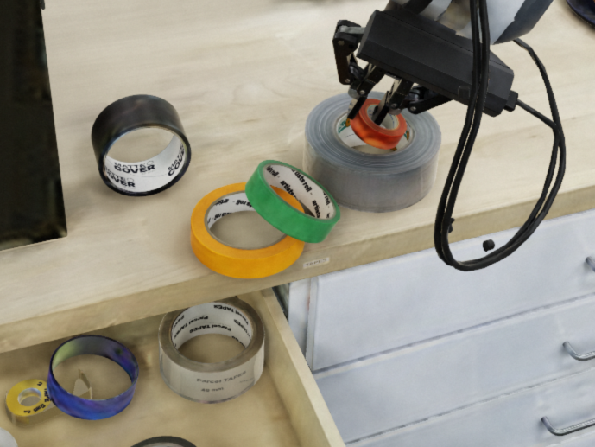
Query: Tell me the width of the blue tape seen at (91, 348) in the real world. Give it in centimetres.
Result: Around 8.2 cm, I'd say.
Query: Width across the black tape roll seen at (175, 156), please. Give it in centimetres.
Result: About 8.7 cm.
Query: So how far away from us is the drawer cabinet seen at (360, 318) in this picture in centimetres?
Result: The depth is 103.4 cm.
